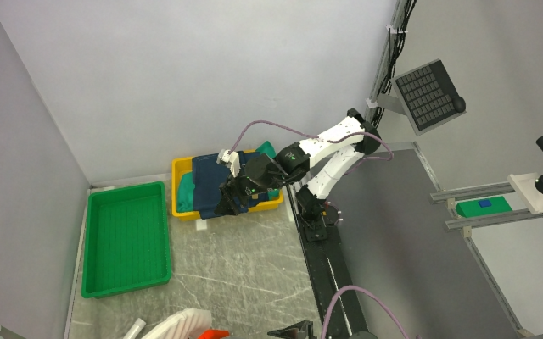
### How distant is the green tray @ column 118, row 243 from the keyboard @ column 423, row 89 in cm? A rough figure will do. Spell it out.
one hundred ten centimetres

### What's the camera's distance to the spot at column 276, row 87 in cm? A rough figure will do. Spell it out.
one hundred twenty-three centimetres

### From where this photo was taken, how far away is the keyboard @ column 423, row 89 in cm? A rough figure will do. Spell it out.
one hundred nineteen centimetres

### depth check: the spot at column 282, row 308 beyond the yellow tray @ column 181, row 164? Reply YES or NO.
NO

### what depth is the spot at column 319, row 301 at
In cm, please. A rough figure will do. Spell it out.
one hundred twelve centimetres

